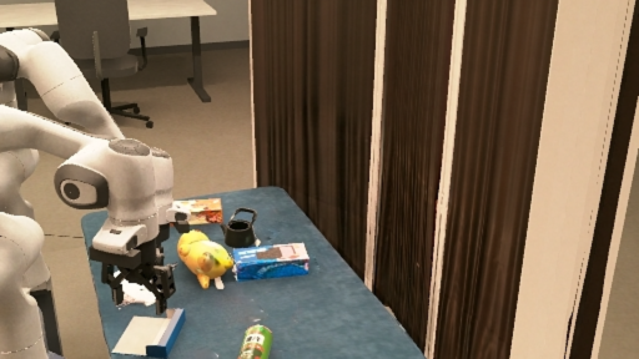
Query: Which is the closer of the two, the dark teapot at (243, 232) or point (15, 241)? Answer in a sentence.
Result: Pretty sure it's point (15, 241).
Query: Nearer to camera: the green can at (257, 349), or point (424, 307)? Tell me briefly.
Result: Looks like the green can at (257, 349).
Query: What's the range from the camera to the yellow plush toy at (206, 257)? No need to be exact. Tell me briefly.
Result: Around 7 ft.
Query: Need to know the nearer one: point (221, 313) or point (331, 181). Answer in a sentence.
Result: Pretty sure it's point (221, 313).
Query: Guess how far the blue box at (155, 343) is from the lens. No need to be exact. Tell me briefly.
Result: Estimated at 6 ft.
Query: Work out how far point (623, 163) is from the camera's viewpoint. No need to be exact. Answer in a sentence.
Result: The depth is 6 ft.
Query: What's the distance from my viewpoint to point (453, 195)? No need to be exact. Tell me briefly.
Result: About 7 ft.
